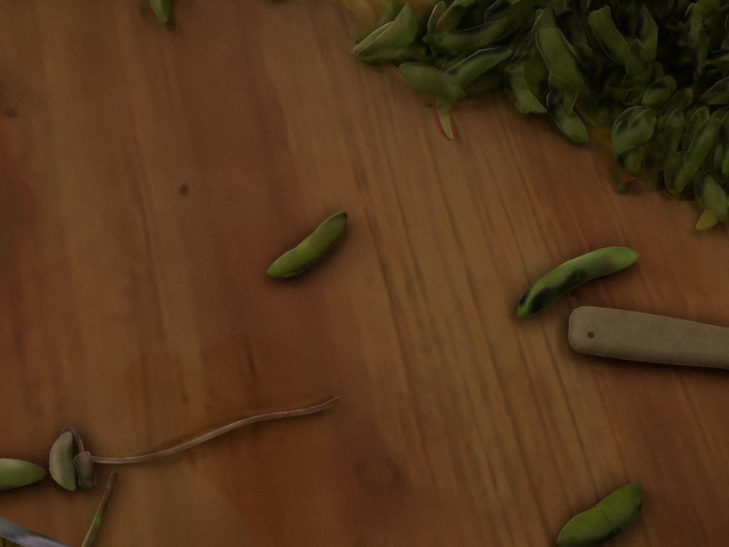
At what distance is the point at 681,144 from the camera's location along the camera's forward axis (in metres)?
0.387

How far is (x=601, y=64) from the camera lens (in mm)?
390

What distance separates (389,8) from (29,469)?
28.4 centimetres

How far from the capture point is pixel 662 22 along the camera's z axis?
38.2cm

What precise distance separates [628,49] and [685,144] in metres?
0.055

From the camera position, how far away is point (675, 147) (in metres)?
0.376

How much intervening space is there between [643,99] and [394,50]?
0.128 m

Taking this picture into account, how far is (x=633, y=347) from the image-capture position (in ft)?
1.119

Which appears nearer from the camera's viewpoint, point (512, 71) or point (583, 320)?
point (583, 320)

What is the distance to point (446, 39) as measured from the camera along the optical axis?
0.383m

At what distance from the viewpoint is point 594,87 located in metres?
0.392

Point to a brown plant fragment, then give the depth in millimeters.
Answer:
(87,468), 324 millimeters

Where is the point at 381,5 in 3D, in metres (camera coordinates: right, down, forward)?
(0.009, -0.143, 0.403)

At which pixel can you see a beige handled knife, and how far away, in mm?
(688, 339), 343 mm

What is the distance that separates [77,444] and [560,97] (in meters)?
0.281

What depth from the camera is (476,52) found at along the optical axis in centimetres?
38.4

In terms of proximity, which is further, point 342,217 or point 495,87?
point 495,87

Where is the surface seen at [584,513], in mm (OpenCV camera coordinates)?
(93, 102, 322)

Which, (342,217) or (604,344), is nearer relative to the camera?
(604,344)

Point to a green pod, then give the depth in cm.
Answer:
(583, 263), 35.7 cm
